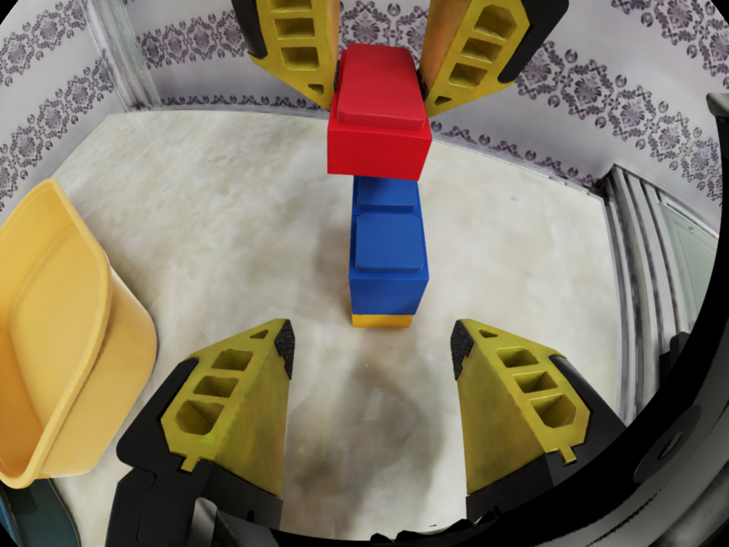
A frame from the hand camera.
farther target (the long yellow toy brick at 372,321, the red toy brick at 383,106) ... the long yellow toy brick
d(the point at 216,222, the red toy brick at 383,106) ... 171 mm
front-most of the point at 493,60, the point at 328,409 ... the point at 493,60
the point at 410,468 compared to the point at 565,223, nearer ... the point at 410,468
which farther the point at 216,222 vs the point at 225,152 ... the point at 225,152
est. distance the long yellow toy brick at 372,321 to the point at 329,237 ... 69 mm
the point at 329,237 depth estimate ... 199 mm
